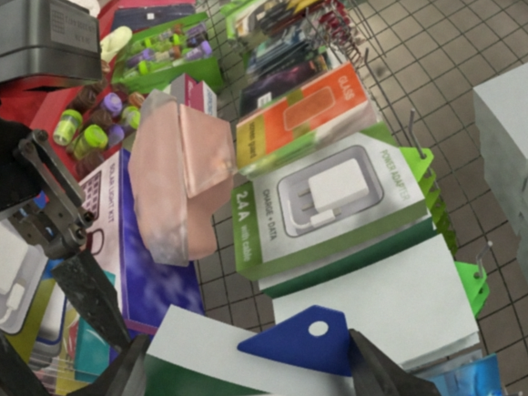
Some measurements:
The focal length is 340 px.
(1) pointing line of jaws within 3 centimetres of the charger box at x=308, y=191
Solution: no
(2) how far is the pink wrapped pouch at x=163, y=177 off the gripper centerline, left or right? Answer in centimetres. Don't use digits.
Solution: left by eight centimetres
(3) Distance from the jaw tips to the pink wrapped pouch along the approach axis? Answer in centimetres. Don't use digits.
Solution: thirty centimetres
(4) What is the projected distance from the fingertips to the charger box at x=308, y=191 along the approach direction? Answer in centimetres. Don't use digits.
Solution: nineteen centimetres
